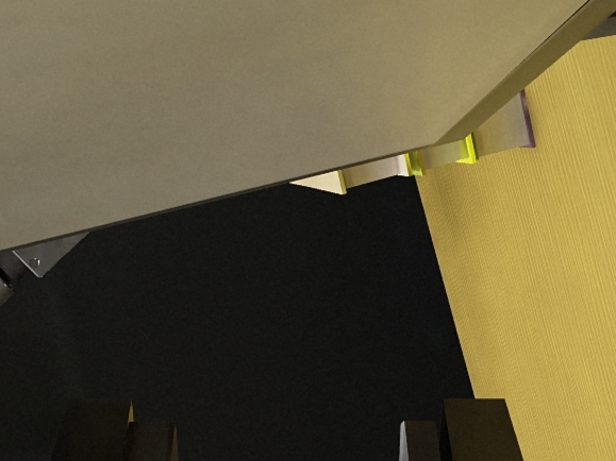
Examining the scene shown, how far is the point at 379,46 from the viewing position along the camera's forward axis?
334mm

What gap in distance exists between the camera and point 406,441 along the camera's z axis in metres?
0.083

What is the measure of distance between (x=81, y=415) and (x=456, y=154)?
687 mm

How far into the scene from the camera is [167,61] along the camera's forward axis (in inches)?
11.58

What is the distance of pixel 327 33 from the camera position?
0.308 m

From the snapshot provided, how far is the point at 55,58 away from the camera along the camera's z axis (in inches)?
10.62

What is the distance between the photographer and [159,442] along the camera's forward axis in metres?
0.084

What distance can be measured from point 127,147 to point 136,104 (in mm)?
45

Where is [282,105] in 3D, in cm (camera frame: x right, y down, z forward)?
(-0.7, -3.5, 37.0)

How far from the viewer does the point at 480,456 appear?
0.082 metres

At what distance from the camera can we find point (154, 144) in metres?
0.375

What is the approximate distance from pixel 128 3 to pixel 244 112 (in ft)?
0.388

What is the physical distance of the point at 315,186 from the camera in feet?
2.677

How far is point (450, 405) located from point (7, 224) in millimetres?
362

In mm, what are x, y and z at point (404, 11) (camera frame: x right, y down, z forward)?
(23, -52, 308)

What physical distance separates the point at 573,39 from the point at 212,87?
12.7 centimetres

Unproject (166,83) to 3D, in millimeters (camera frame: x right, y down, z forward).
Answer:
(-34, -35, 313)
